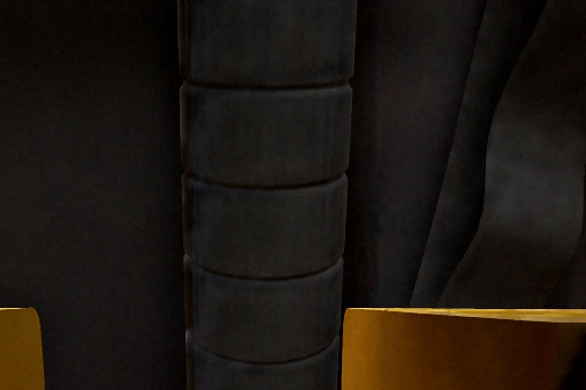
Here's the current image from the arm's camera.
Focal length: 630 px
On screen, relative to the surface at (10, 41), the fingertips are lower.
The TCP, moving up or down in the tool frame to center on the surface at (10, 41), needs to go 0.041 metres up.
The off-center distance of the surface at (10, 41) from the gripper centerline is 0.029 metres to the left.
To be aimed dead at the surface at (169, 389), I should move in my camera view down.
